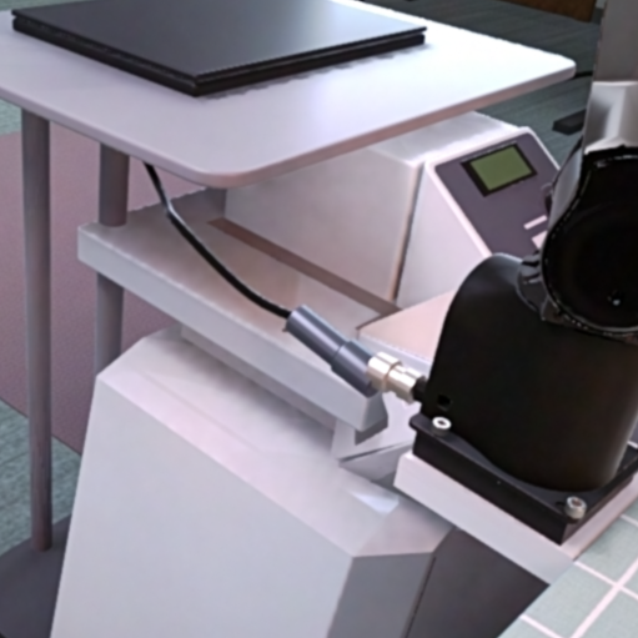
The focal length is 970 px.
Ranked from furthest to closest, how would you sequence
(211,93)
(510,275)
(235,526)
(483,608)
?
(483,608), (235,526), (211,93), (510,275)

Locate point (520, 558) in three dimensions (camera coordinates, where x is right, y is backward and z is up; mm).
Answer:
(95, -456, -113)

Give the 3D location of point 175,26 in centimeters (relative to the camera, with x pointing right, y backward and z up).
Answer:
(-12.6, -85.9, 25.5)

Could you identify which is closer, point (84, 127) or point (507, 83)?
point (84, 127)

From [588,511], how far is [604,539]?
0.069 ft

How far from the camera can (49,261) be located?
97.0 cm

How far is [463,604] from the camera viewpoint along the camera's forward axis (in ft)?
2.90

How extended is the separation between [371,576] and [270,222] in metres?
0.32

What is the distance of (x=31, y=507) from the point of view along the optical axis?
113.2cm

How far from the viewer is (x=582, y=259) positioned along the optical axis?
15.06 inches

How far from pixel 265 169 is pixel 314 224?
20.1 centimetres

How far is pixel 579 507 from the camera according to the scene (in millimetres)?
424

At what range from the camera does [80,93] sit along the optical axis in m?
0.73

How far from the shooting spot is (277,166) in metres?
0.65

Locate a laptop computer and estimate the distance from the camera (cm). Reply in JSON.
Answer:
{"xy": [220, 53], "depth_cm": 79.9}

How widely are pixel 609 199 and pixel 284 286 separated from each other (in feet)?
1.52

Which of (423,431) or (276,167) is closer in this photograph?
(423,431)

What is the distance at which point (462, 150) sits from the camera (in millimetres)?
784
